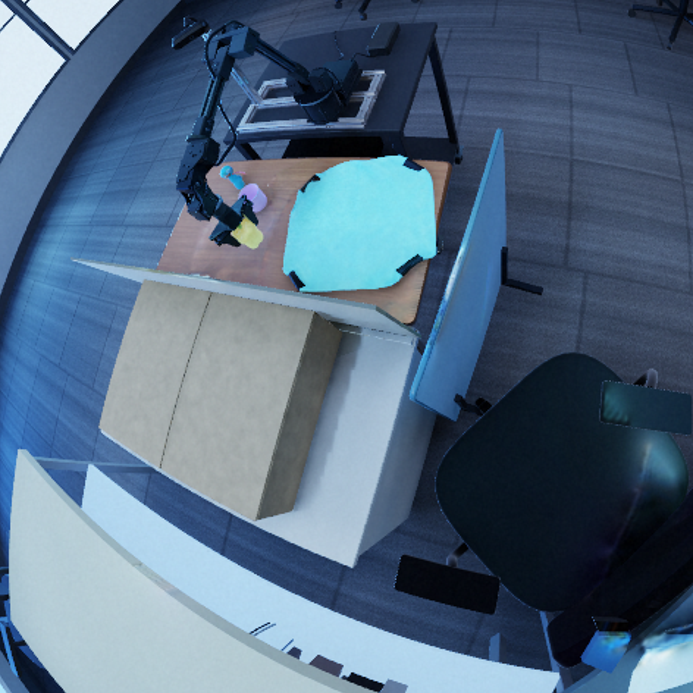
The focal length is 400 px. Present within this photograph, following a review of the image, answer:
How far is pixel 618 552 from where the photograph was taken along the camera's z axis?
0.62m

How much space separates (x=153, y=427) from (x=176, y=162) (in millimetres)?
2050

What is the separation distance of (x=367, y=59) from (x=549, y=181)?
33.85 inches

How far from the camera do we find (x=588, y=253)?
46.94 inches

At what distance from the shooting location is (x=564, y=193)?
4.166 feet

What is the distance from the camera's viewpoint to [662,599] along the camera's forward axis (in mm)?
417

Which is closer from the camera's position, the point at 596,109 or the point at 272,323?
the point at 272,323

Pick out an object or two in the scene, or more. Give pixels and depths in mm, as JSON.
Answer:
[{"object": "turquoise cloth", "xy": [341, 216], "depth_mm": 740}, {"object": "thin upright panel", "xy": [218, 282], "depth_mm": 596}, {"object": "shipping box", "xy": [181, 353], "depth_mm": 774}]

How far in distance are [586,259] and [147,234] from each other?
2228 millimetres

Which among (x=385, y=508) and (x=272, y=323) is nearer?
(x=272, y=323)

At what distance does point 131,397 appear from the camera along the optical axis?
2.637ft

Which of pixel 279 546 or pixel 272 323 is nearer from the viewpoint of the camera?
pixel 272 323

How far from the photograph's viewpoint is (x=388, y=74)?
32.96 inches

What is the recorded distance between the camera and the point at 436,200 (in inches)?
26.66

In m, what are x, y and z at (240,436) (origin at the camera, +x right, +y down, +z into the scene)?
(-0.189, 0.160, 0.676)

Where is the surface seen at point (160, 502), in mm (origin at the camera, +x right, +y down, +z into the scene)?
(-851, 715, 1587)

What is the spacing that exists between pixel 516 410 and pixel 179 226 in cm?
90.5

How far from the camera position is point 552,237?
125.3cm
